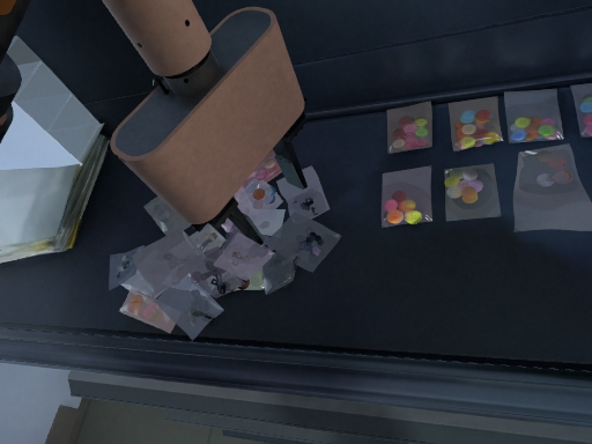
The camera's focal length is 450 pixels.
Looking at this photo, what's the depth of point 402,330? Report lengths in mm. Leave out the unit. 403
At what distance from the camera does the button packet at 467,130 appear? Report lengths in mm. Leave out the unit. 476
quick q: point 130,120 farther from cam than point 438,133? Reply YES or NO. NO
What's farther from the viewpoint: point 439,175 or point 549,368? point 439,175
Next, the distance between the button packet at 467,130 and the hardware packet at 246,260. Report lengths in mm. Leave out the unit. 275
